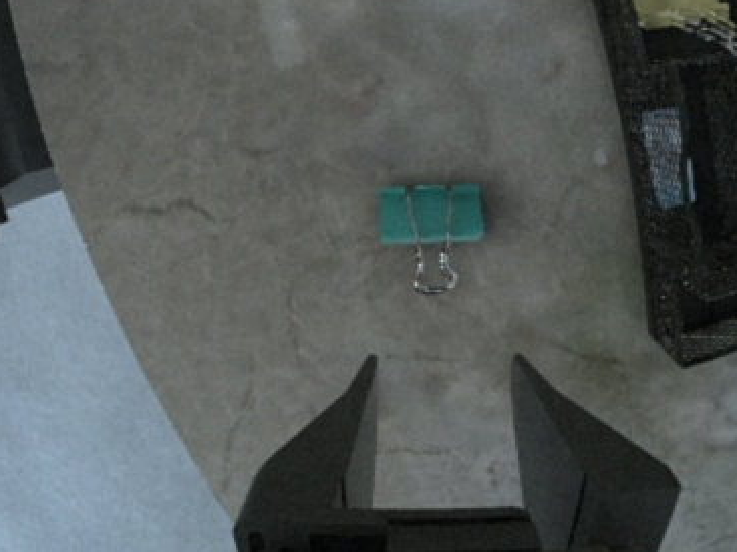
- How distant is the black mesh desk organizer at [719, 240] from the gripper fingertips? Use mm. Just the number.
= 189
- How much reach is still needed along the approach axis to get level with the spot at [127, 67]? Use mm. Just the number.
= 94
- Please give the three-axis offset from the jaws to the spot at [685, 466]. Use mm.
= right: 187, down: 133, forward: 110
- how much to nudge the hand left or right for the spot at [127, 67]
Use mm.
= left: 161
- Looking at this frame, how far are the fingertips from the spot at [95, 230]? Use mm. Just the number.
= 220
- Vertically, in the tool's frame, how far is it from the tool tip's line to the spot at [127, 67]? Use mm.
= up: 125
